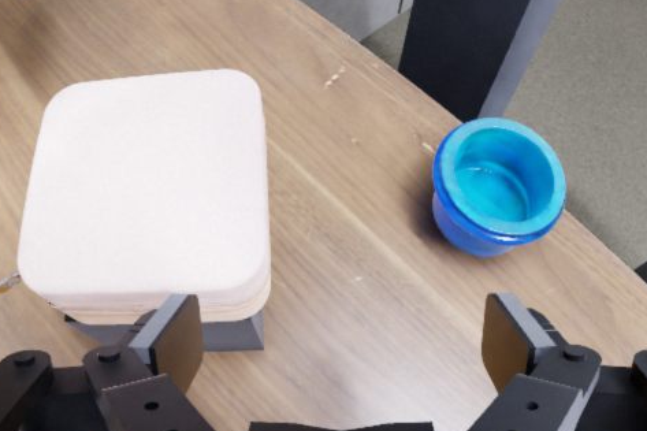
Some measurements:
Distance, please: fingertips to the blue bowl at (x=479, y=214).
A: 14.8 centimetres
B: 26.7 centimetres
A

Still short of the pink square box at (x=175, y=200) after the jaws advance 10 centimetres straight ahead?
A: No
B: Yes
A

What two moves in the plane perpendicular to the gripper's axis would put the TCP in line with the pink square box at (x=175, y=200)?
A: 6.1 centimetres left, 2.7 centimetres down
B: 6.1 centimetres left, 2.7 centimetres up
C: 6.1 centimetres right, 2.7 centimetres up
D: 6.1 centimetres right, 2.7 centimetres down
B

If the gripper were to line up with the point at (x=17, y=108), would it shift left or right?
A: left
B: right
A

